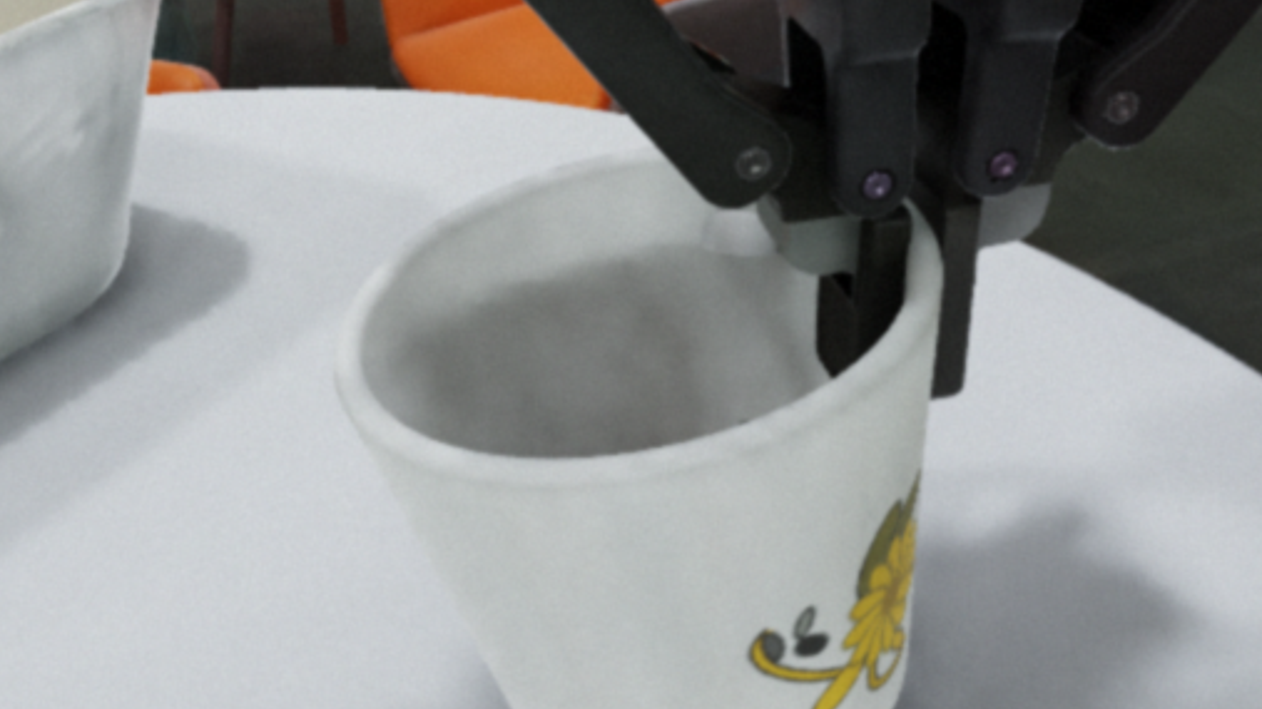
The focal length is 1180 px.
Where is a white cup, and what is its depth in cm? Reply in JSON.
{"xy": [713, 458], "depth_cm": 14.5}
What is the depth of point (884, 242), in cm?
17.7
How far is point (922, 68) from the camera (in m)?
0.186
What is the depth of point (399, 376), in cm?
19.8
